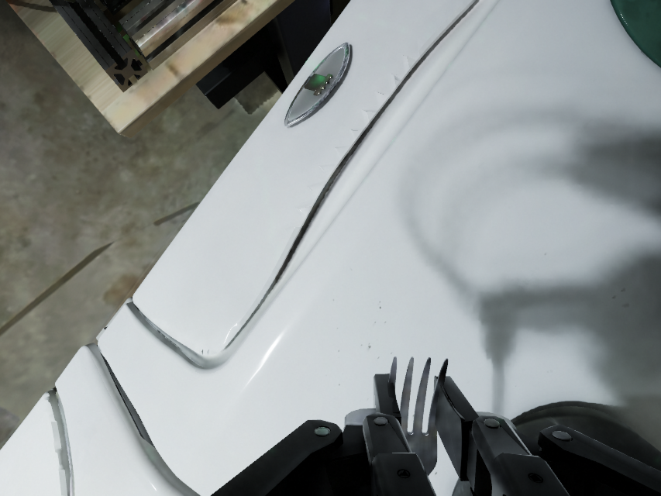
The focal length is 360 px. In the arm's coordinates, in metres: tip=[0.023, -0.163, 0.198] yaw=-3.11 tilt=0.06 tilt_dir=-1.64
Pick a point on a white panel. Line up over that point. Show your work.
White panel: pixel (202, 274)
Where the gripper would land: (379, 323)
Offset right in the picture ≈ -0.162 m
Offset up in the picture ≈ 0.033 m
Picture right, in the arm's axes = (cos(yaw), sin(yaw)) = (cos(-3.11), sin(-3.11)) = (-1.000, -0.032)
Picture up, in the arm's axes = (-sin(yaw), cos(yaw)) = (0.032, -1.000)
Move = offset right · picture right + offset up · picture up = -0.162 · (-1.000, -0.032) + 0.033 · (0.032, -1.000) = (0.163, -0.028) m
Target = tip + move = (0.023, -0.163) + (0.163, -0.028) = (0.186, -0.191) m
Distance to move = √(0.163² + (-0.028)²) = 0.165 m
Lined up to begin with (within 0.02 m)? 0.165 ≥ 0.02, so no
